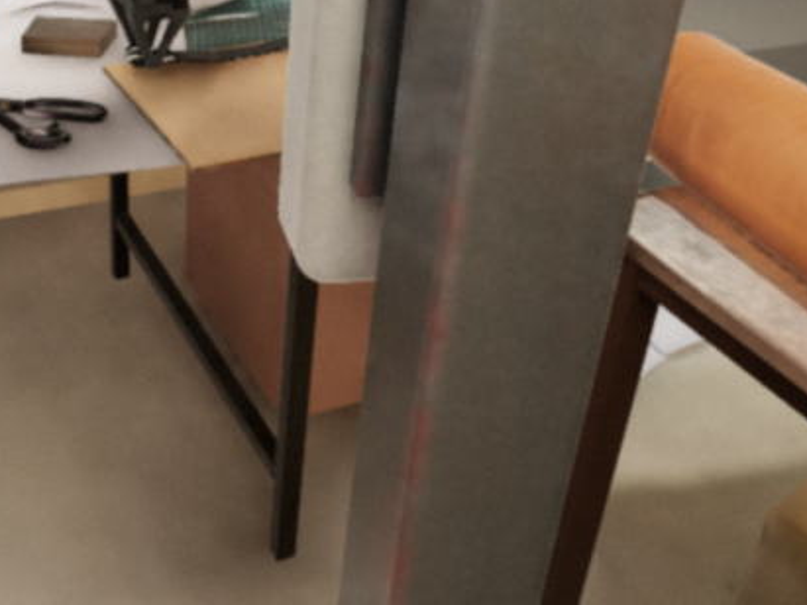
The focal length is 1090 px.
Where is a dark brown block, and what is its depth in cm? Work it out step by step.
Pixel: (95, 36)
Endpoints: (23, 34), (113, 39)
Size in the image = √((113 − 23)² + (39 − 34)²) = 90 px
Physical size ≈ 10.2 cm
Distance = focal length × physical size ÷ size in the image = 1090 × 10.2 ÷ 90 = 123.5 cm
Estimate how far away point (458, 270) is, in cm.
54.4
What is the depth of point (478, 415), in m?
0.59
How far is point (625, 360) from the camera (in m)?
1.01
